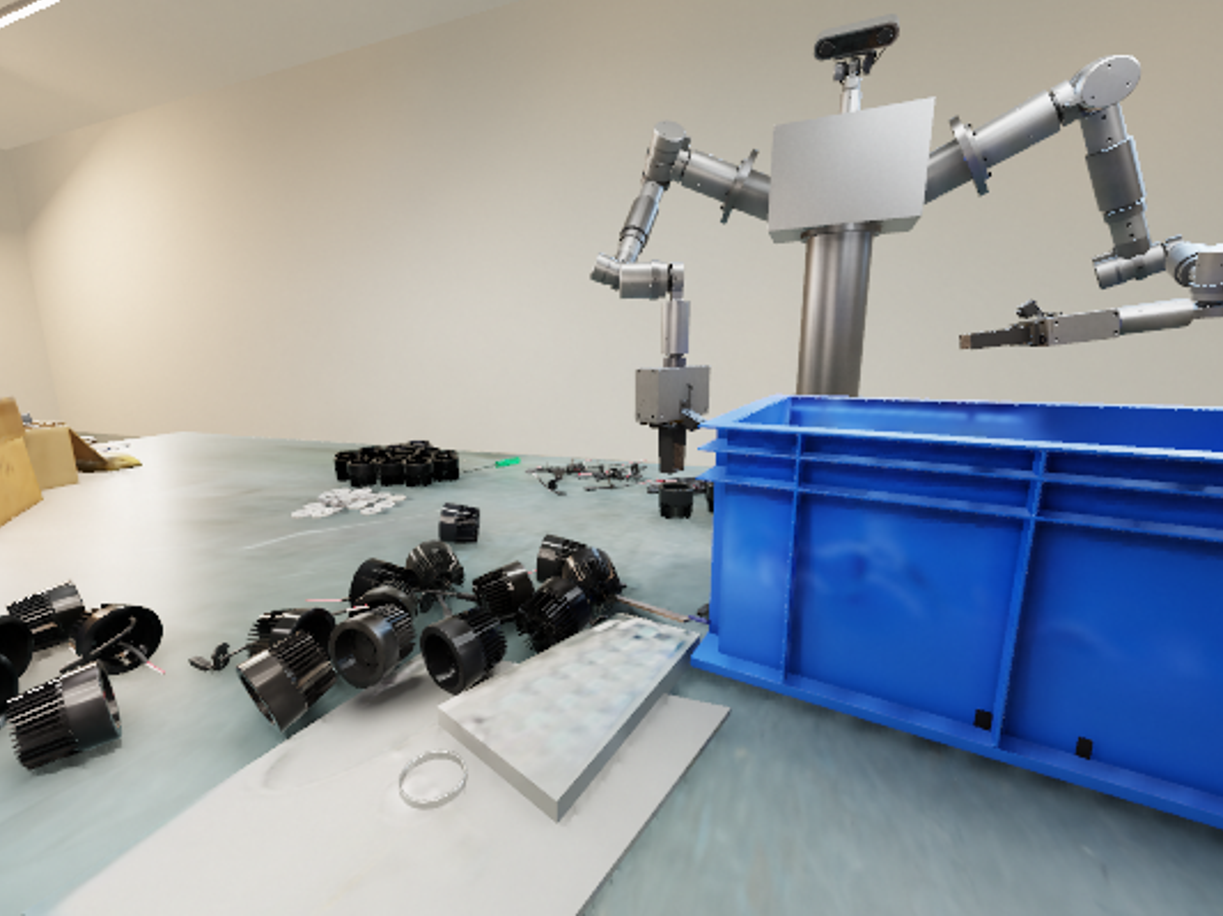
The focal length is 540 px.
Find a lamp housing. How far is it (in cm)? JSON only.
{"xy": [567, 614], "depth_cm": 50.0}
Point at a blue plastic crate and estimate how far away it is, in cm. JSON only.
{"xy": [1093, 614], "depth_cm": 33.6}
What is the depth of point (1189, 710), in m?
0.320
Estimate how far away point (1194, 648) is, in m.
0.314
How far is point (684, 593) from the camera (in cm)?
62.9
